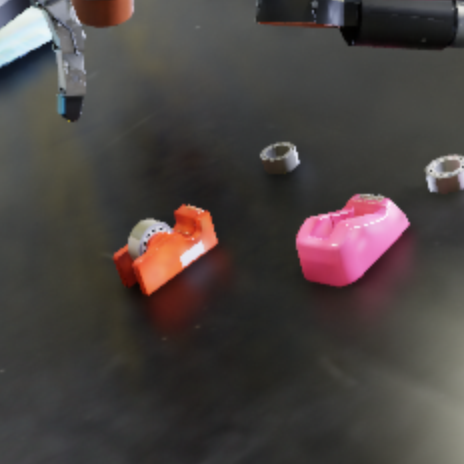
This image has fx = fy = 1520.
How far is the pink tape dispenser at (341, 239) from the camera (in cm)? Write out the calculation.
True span: about 10.1 cm
Edge pixels: (304, 277), (383, 198)
Span in pixels = sqrt((383 - 304)^2 + (277 - 198)^2) = 112 px
Depth = focal length * true span / span in pixels = 1520 * 10.1 / 112 = 137.1 cm
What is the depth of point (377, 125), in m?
1.53
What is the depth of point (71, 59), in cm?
145.1
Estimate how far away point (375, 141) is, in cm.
150.3
